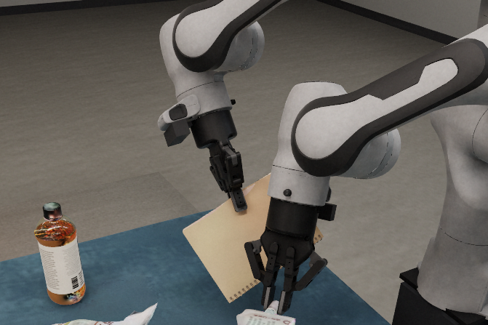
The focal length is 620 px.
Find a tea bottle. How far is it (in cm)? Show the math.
Pixel: (49, 236)
Opposite edges: (42, 263), (80, 256)
Apparent size = √((80 - 42)² + (263 - 256)²) = 39 px
Actual size ≈ 6.5 cm
Depth = focal length × actual size / apparent size = 620 × 6.5 / 39 = 103.3 cm
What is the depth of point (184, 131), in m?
1.03
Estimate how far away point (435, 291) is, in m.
1.15
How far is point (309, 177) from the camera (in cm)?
89.3
